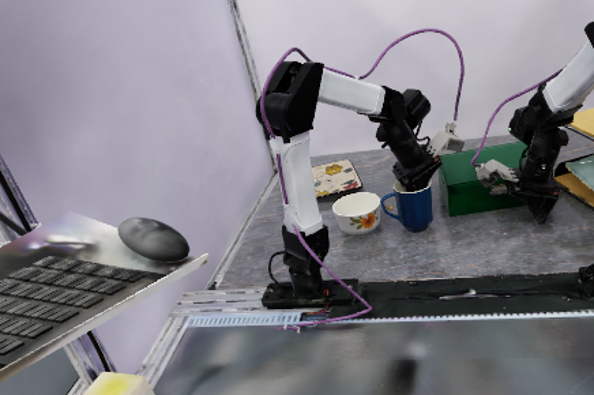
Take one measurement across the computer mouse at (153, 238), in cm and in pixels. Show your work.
Physical size ≈ 5.4 cm
Opposite edges: (144, 257), (162, 222)
Apparent size = √((162 − 144)² + (257 − 222)²) = 39 px
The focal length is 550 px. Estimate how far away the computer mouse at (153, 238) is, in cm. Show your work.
Distance from the camera = focal length × physical size ÷ apparent size = 550 × 5.4 ÷ 39 = 76.2 cm
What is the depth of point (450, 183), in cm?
125.6
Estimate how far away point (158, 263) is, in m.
0.71
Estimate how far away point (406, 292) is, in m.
1.09
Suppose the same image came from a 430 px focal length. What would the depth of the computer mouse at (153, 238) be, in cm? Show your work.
Distance from the camera = focal length × physical size ÷ apparent size = 430 × 5.4 ÷ 39 = 59.5 cm
